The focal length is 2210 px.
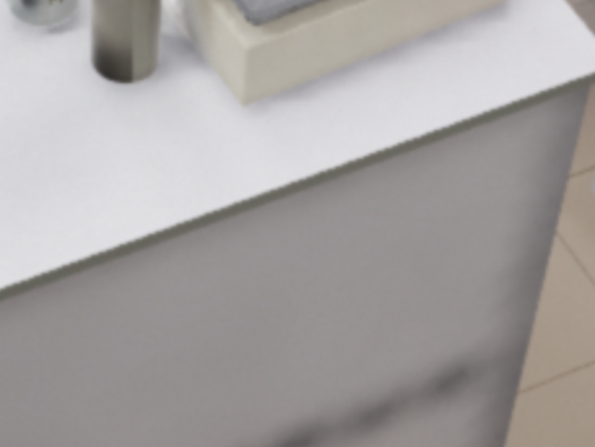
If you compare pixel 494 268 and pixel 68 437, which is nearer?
pixel 68 437

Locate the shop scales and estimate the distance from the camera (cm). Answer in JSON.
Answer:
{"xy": [323, 29], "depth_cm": 230.2}

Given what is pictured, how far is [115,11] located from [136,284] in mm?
283

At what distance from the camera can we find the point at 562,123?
2.479 m

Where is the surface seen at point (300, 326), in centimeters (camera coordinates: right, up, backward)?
(0.3, -11.7, -251.9)

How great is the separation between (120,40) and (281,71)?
0.560ft

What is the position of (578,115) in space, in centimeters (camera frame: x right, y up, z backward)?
(31.6, 12.1, -248.3)

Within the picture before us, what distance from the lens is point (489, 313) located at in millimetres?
2714

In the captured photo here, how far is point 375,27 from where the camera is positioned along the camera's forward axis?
92.47 inches

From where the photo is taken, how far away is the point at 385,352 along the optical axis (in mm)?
2658

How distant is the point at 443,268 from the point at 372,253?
0.436 ft

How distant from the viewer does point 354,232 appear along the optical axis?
2.433m

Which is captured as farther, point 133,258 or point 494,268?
point 494,268

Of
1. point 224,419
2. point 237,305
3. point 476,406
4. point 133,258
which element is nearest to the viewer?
point 133,258

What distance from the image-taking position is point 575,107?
2.469 m

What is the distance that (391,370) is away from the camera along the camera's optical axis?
2696 mm

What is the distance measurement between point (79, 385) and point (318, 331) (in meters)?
0.307

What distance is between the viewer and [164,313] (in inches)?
93.15
